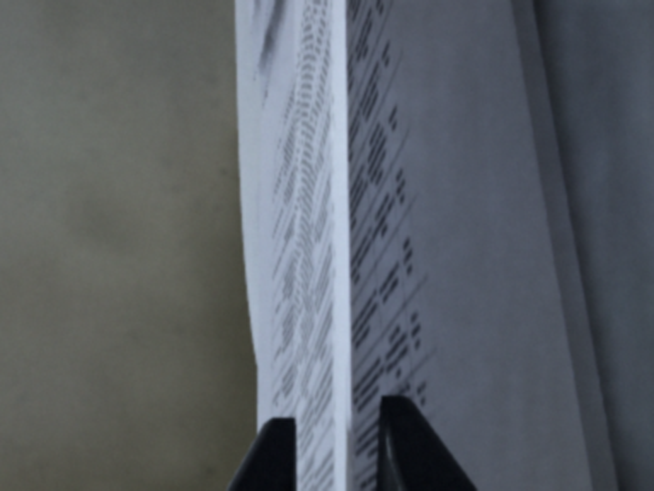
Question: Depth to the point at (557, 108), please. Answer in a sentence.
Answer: Along the camera's viewing axis, the point at (557, 108) is 6.3 in out.

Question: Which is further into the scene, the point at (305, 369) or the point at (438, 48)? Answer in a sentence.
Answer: Seen from the camera, of the point at (305, 369) and the point at (438, 48) the further one is the point at (305, 369).

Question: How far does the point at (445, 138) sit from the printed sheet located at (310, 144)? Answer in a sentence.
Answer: As the crow flies, the printed sheet located at (310, 144) to the point at (445, 138) is 3.4 in.

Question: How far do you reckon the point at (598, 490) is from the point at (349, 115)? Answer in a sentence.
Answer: In the real scene, the point at (598, 490) and the point at (349, 115) are separated by 6.4 in, point to point.

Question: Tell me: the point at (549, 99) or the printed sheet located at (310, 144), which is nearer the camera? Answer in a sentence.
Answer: Of the point at (549, 99) and the printed sheet located at (310, 144), the one in front from the camera's view is the point at (549, 99).

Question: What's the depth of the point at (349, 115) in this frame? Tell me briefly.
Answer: The depth of the point at (349, 115) is 11.3 in.

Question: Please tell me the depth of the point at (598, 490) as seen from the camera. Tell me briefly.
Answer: The depth of the point at (598, 490) is 5.6 in.

